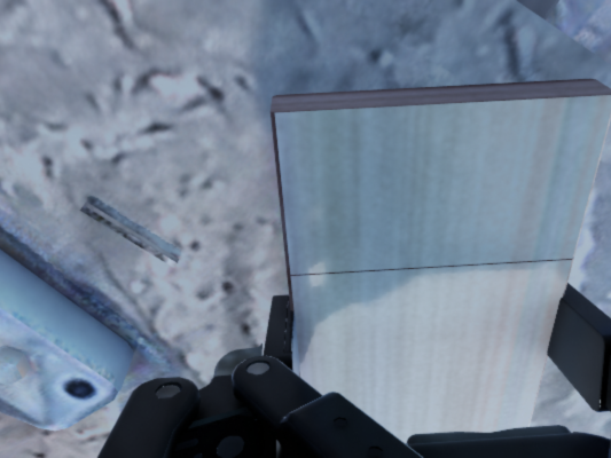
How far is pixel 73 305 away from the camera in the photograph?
0.778 ft

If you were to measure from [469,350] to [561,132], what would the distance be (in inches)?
2.74

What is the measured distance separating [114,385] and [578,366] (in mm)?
187

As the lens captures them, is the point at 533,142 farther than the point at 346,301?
No

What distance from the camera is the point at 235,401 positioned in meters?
0.11

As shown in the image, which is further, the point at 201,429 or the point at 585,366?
the point at 585,366

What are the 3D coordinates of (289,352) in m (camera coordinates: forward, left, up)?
(0.124, 0.004, -0.029)

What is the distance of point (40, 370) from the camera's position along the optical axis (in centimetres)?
22.6

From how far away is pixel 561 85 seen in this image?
11.8 centimetres

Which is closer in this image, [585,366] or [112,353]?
[585,366]

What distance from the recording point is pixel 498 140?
11.7 cm

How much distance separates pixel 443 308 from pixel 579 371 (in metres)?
0.04

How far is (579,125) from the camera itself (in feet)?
0.38

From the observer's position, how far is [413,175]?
4.79 inches

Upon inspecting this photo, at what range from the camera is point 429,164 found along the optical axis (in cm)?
12.0

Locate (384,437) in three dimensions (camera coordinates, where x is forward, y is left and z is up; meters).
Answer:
(0.085, -0.013, -0.034)

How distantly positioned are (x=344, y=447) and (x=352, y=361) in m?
0.07
